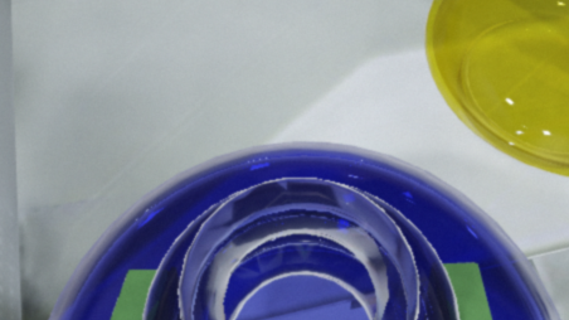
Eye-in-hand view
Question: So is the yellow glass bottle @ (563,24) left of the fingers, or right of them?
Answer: right

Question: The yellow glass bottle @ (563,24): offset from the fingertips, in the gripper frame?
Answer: right by 10.9 cm, up by 1.6 cm and forward by 15.7 cm

